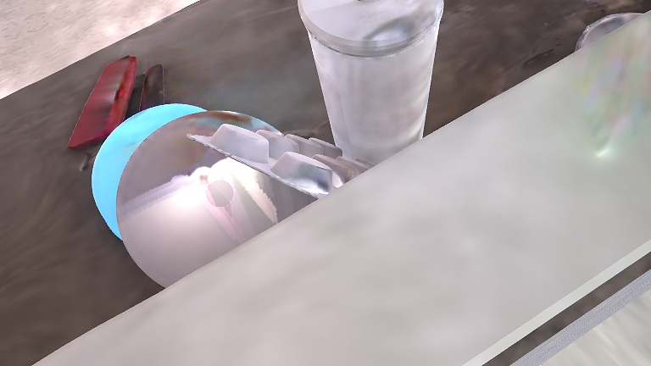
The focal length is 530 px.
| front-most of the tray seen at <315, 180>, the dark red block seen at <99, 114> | The tray |
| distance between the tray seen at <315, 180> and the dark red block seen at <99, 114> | 21 inches |
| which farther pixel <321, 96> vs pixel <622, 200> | Pixel <321, 96> |
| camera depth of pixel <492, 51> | 35 inches |
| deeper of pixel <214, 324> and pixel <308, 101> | Pixel <308, 101> |
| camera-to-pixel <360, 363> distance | 11 inches |
